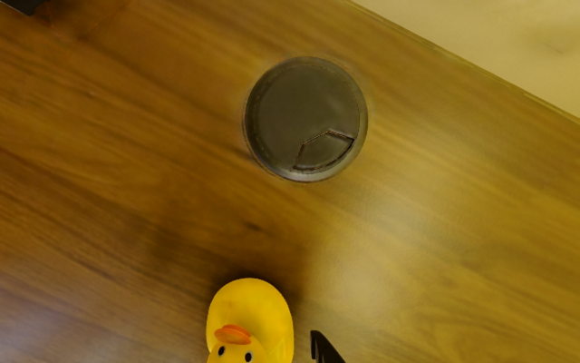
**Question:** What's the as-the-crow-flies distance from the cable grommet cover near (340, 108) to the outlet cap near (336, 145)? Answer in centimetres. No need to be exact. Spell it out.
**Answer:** two centimetres

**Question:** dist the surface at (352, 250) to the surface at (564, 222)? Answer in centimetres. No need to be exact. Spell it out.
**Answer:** twelve centimetres

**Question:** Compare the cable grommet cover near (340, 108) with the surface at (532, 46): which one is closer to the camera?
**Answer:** the cable grommet cover near (340, 108)

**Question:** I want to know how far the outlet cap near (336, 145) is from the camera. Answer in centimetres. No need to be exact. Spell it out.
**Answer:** twelve centimetres

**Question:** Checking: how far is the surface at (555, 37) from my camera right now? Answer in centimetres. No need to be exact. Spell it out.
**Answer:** fifty-two centimetres

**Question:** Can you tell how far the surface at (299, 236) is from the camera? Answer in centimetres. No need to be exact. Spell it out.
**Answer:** thirteen centimetres

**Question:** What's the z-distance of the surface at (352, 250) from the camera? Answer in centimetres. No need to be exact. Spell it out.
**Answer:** thirteen centimetres

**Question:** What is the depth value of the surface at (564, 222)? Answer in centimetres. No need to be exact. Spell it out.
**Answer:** twelve centimetres

